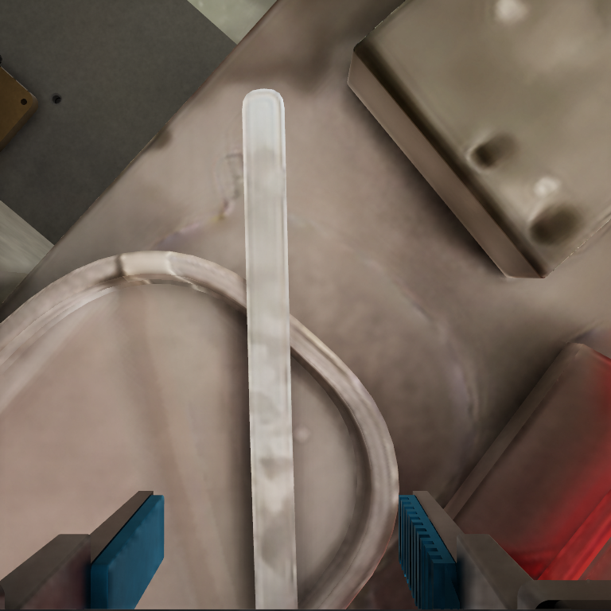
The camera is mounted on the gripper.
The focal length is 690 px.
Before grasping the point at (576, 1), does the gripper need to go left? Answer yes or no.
no

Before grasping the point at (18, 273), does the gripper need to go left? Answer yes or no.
yes

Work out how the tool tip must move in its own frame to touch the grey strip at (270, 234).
0.5 cm to the left / 7.6 cm up / 3.7 cm forward

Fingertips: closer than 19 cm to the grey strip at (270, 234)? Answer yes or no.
yes

